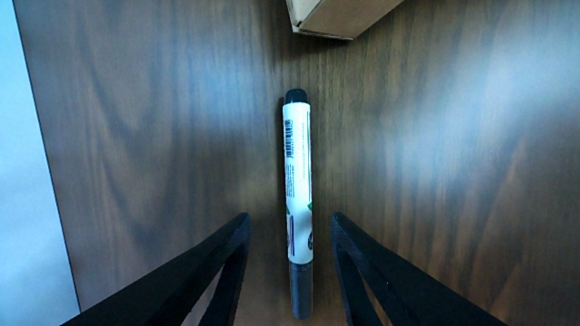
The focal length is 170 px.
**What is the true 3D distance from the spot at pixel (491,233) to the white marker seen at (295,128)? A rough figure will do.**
13cm

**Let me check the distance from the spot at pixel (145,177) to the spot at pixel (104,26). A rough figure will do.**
12cm

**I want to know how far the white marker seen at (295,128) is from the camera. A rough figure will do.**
9cm

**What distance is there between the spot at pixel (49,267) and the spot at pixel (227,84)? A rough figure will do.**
23cm

